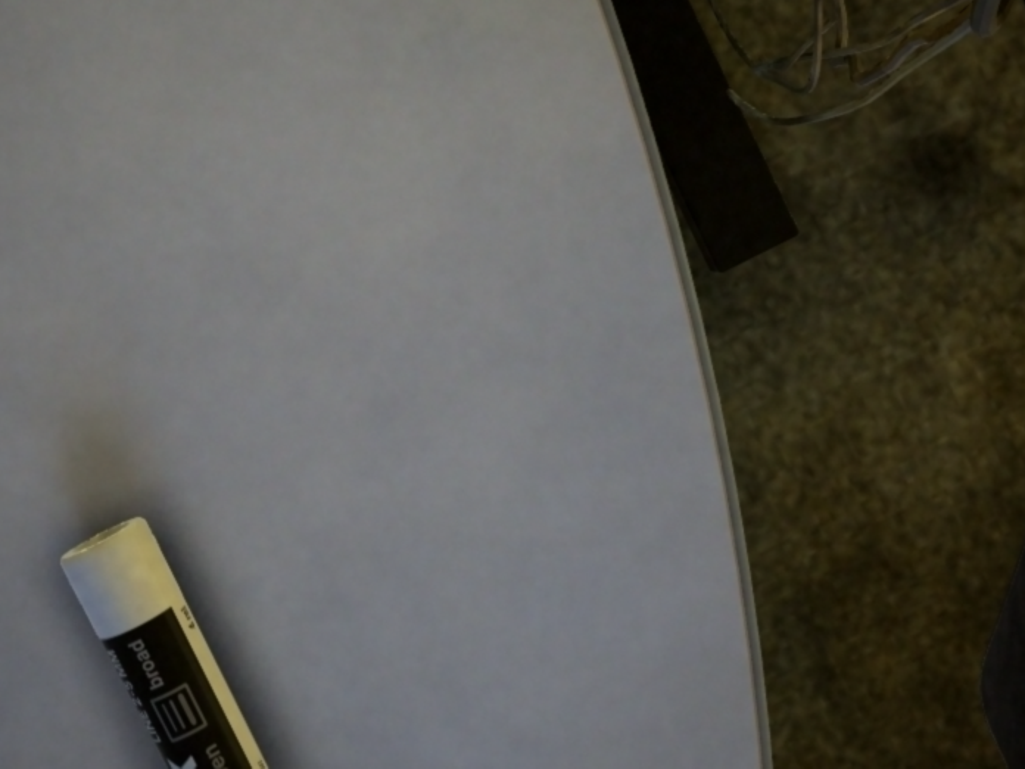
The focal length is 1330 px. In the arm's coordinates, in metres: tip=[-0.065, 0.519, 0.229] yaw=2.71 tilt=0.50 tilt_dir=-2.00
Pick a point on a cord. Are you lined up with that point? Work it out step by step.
Cord: pixel (994, 5)
Going straight down, the gripper lands at: (395, 322)
Offset right in the image ≈ 0.110 m
Offset up in the image ≈ 0.060 m
Image right, in the arm's axes = (cos(yaw), sin(yaw)) = (cos(2.71), sin(2.71)) = (-0.908, 0.418)
Image up, in the arm's axes = (-sin(yaw), cos(yaw)) = (-0.418, -0.908)
Move = offset right × image right + offset up × image up = 0.110 × (-0.908, 0.418) + 0.060 × (-0.418, -0.908) = (-0.125, -0.009) m
Target = tip + move = (-0.065, 0.519) + (-0.125, -0.009) = (-0.190, 0.510) m
Length of the move = √((-0.125)² + (-0.009)²) = 0.125 m
Lined up (within 0.02 m)? 0.125 ≥ 0.02, so no
